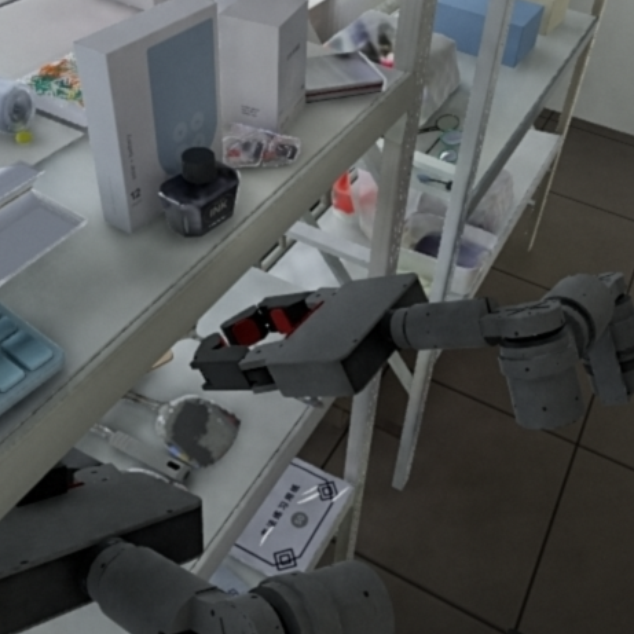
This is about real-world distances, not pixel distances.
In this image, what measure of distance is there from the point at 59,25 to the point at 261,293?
0.483 meters

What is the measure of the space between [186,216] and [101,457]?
0.474 m

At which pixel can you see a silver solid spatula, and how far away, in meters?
(197,422), 0.980 meters

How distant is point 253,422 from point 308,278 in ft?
2.985

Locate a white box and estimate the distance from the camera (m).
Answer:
[167, 69], 0.558 m

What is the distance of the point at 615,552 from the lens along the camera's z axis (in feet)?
6.235

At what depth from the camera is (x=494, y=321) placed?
67.8cm

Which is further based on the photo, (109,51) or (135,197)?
(135,197)

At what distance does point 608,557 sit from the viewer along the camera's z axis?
1890 mm

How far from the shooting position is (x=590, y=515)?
1.971 meters

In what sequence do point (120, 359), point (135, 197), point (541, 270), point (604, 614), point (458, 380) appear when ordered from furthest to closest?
point (541, 270) > point (458, 380) > point (604, 614) > point (135, 197) > point (120, 359)

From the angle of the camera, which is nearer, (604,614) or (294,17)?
(294,17)

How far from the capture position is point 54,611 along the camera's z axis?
1.786 feet

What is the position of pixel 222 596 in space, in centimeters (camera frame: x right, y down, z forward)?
(-5.6, 16.7, 47.1)

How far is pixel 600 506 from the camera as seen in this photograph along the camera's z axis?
1.988 metres

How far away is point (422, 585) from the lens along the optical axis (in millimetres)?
1832

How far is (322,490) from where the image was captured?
1470 mm

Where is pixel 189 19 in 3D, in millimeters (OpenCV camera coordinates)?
(-98, -228, 553)

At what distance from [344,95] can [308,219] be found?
78.2 cm
